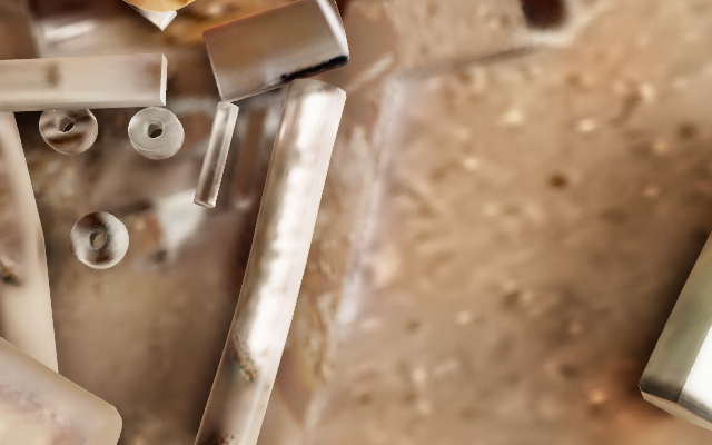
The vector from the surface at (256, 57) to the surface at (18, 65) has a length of 0.052 m.
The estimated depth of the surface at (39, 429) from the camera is 0.122 m.
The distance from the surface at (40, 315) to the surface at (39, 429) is 0.035 m.
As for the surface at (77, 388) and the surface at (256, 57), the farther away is the surface at (256, 57).
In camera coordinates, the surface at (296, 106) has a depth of 0.155 m.
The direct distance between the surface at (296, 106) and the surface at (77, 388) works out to 0.073 m.
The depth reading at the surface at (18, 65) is 0.152 m.
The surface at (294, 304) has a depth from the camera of 0.152 m.
